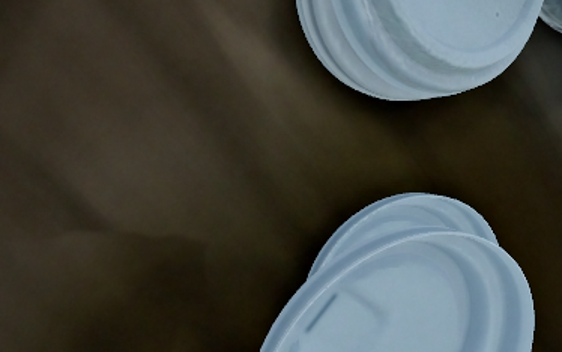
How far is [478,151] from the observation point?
23.4 cm

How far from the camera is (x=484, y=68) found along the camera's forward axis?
19.0cm

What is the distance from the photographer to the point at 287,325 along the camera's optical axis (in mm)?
136

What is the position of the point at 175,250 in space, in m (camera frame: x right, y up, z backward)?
(-0.035, -0.024, -0.201)

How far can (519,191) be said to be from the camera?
24.8cm

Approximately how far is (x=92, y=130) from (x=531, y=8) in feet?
0.460

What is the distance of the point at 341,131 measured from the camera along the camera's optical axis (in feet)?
0.690

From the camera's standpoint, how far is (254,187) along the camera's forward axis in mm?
205

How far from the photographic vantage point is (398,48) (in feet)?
0.573

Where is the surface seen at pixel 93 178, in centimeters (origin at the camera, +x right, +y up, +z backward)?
(-5.7, 0.0, -18.5)

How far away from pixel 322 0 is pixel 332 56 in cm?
1.8

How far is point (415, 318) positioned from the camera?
16.7 cm

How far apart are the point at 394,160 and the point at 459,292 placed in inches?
2.42

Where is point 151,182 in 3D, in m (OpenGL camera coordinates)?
(-0.041, -0.002, -0.191)

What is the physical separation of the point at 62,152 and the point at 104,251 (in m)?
0.035

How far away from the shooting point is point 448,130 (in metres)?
0.226
